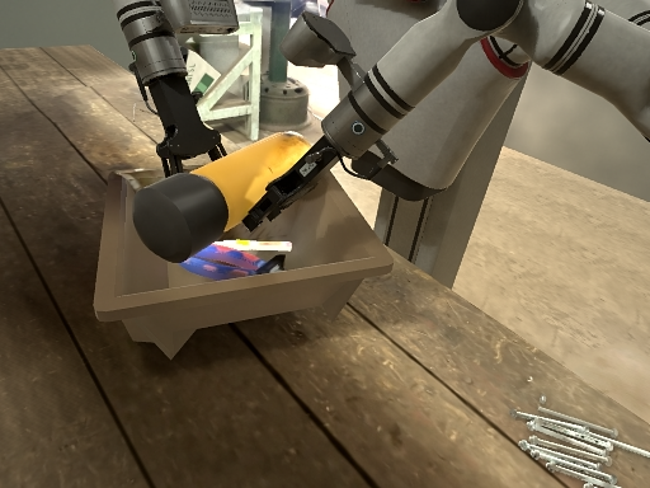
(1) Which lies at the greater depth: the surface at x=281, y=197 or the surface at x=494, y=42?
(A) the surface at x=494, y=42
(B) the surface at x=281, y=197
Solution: A
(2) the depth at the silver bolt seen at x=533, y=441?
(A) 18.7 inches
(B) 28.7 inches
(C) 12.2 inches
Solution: A
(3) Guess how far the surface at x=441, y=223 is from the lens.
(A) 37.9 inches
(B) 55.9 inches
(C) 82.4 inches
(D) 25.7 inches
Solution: A
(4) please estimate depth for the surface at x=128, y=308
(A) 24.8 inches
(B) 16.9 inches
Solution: B
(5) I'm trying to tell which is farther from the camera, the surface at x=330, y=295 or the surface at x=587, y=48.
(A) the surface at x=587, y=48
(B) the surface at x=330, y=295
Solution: B
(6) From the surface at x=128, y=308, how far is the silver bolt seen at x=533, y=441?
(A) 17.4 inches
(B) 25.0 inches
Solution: A
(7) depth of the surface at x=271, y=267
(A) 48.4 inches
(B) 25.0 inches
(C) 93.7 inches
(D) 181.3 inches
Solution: B
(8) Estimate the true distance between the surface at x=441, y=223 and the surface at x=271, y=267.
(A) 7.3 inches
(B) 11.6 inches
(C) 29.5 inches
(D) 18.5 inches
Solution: D
